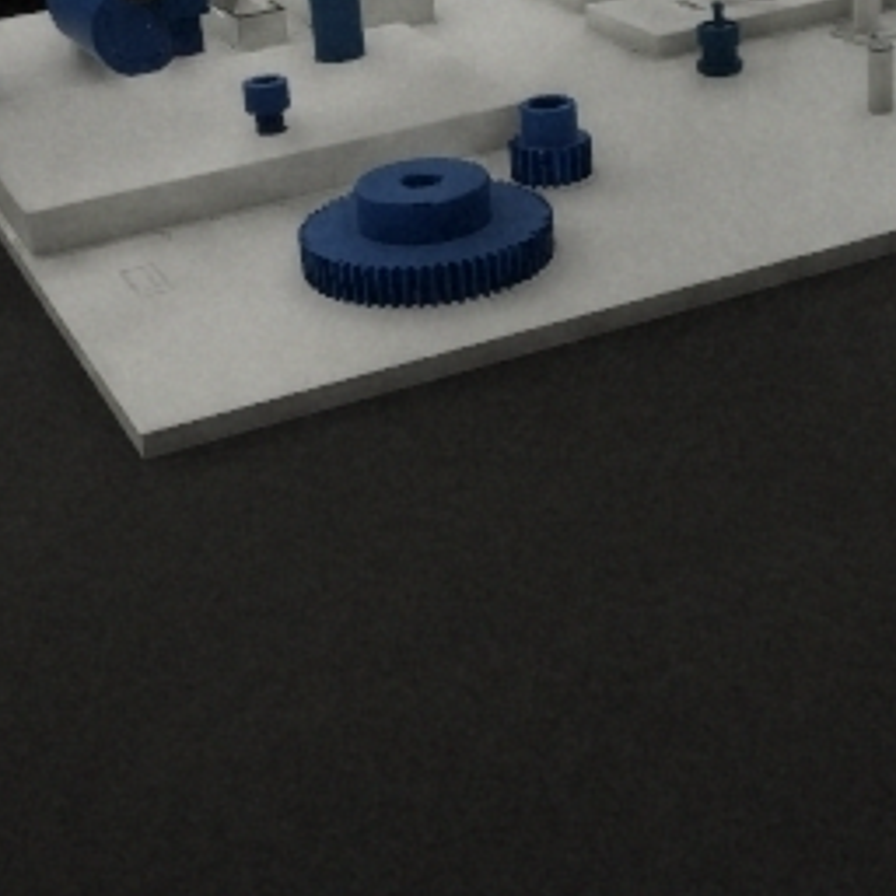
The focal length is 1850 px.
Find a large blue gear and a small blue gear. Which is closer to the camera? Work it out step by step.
Large blue gear: at (372, 253), depth ≈ 43.6 cm
Small blue gear: at (558, 134), depth ≈ 49.2 cm
Depths: 43.6 < 49.2
Answer: large blue gear
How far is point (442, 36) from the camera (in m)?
0.647
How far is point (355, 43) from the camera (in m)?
0.578
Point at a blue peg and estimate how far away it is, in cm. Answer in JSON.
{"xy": [330, 29], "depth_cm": 57.4}
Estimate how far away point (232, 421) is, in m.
0.389
